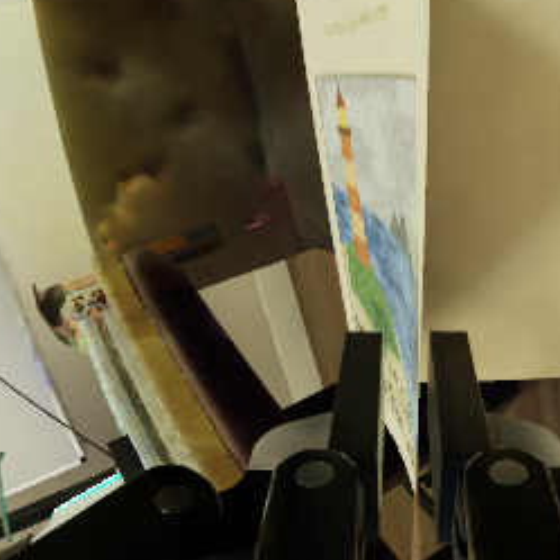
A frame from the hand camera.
[request] Compare the depth of the point at <183, 342> and the point at <520, 439>; which is closer to the camera?
[reply] The point at <520, 439> is nearer the lens.
[request] Estimate the true distance between the point at <376, 421> and the point at <484, 495>.
[reply] Straight line: 24mm.
[request] Based on this photo, what's the distance between the point at <183, 342> and the point at <507, 37>?
[reply] I'd say 418mm.
[request] What's the camera depth reading for the point at <376, 421>?
[reply] Roughly 87mm from the viewpoint.
